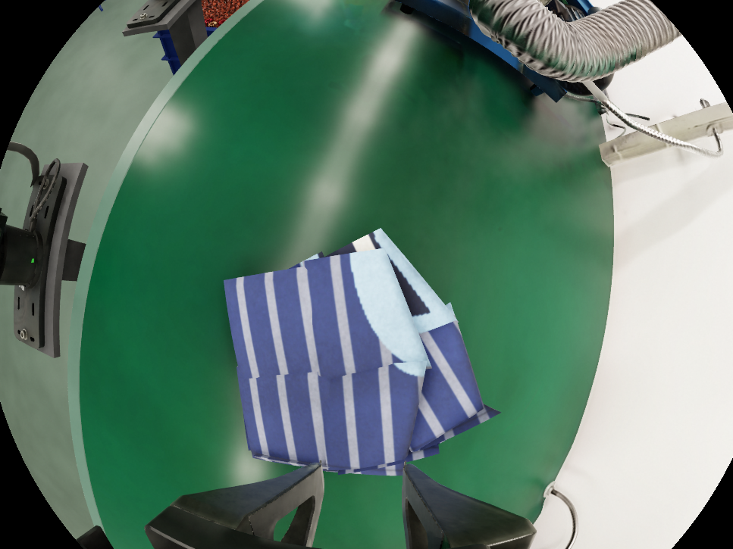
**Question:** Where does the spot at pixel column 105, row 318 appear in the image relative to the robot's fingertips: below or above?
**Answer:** Above

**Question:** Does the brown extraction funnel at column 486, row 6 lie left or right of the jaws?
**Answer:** Right

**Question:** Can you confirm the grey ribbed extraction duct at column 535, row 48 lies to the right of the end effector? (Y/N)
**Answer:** Y

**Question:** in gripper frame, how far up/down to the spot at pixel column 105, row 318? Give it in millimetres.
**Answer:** Up 58 mm

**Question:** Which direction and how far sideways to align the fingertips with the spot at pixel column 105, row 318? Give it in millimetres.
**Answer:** Left 263 mm

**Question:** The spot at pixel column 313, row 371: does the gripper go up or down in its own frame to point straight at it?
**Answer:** Up

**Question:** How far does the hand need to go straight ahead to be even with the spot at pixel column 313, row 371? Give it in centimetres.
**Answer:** 8 cm

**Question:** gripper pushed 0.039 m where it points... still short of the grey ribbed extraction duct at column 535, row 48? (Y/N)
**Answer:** N

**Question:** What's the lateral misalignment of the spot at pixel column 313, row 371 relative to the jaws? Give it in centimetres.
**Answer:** Left 4 cm

